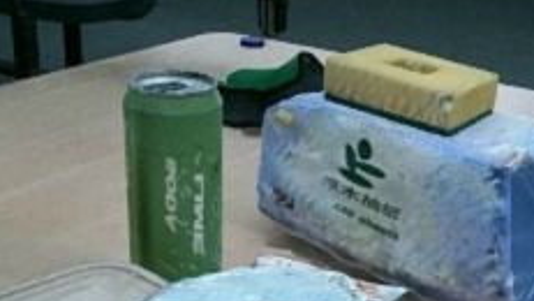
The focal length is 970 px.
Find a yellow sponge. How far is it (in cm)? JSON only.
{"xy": [433, 98], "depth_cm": 62.9}
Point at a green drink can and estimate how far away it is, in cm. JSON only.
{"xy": [186, 221], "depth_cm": 58.0}
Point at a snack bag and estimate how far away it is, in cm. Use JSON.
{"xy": [273, 290], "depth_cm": 48.9}
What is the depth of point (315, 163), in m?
0.678
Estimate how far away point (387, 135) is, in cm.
63.9
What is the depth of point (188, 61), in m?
1.203
